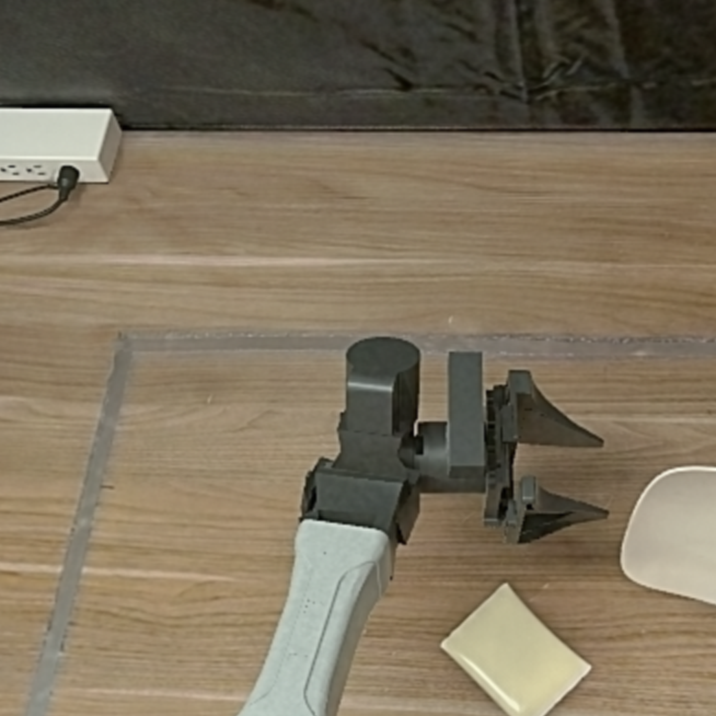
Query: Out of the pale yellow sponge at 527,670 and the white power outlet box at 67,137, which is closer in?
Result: pale yellow sponge
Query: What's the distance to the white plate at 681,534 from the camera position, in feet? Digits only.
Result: 3.9
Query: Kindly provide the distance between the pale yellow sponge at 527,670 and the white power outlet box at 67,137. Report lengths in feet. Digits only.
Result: 2.5
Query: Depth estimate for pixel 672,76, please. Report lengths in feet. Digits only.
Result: 4.6
